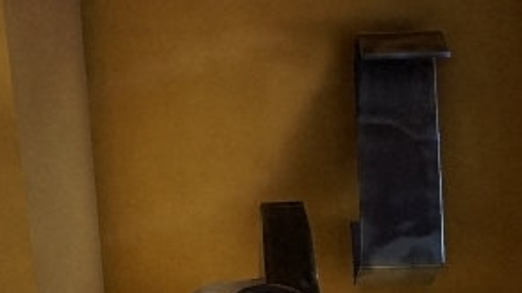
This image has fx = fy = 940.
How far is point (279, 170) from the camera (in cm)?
31.3
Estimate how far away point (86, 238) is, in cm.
30.3
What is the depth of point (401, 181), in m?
0.29
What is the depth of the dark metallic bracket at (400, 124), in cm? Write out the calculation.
Physical size ≈ 7.9 cm
Edges: (397, 285), (402, 32)
Size in pixels = √((402 − 397)² + (285 − 32)²) = 253 px
Distance from the camera = focal length × physical size / size in pixels = 940 × 7.9 / 253 = 29.4 cm
